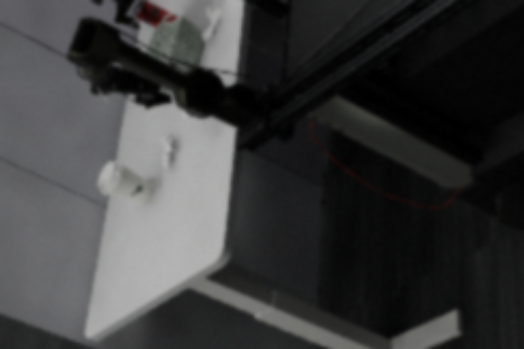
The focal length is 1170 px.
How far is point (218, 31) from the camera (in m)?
3.08
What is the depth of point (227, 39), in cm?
300.6
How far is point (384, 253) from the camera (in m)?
3.32
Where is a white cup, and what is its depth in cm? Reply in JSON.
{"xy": [115, 175], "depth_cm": 290.6}
